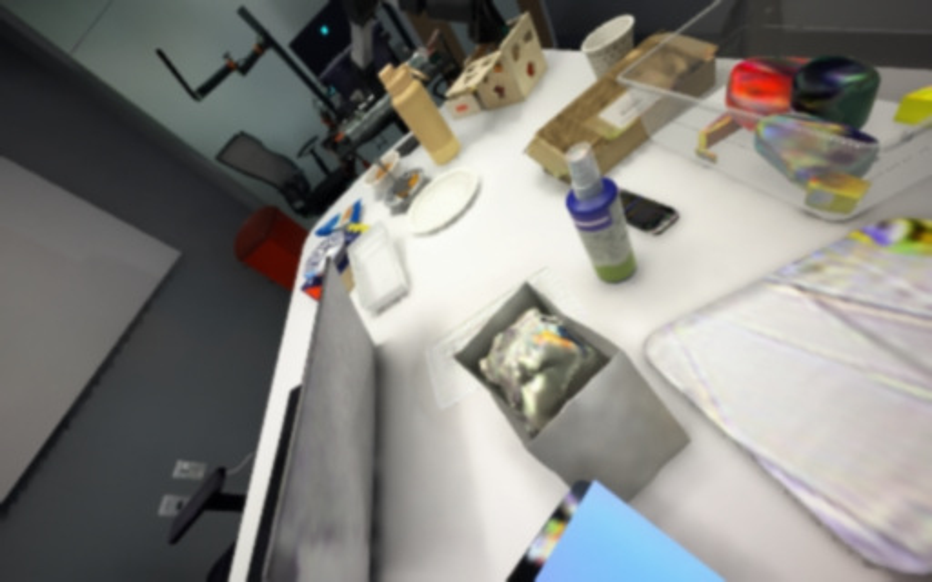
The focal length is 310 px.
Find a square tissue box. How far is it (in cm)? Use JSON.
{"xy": [588, 410], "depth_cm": 23.2}
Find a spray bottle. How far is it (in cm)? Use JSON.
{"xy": [588, 199], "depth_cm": 30.9}
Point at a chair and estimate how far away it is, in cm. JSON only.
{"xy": [348, 184], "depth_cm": 240.2}
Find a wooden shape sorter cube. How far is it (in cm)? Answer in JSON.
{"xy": [525, 51], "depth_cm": 78.5}
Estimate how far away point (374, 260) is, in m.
0.729
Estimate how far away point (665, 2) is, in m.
1.664
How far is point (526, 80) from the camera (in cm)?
81.2
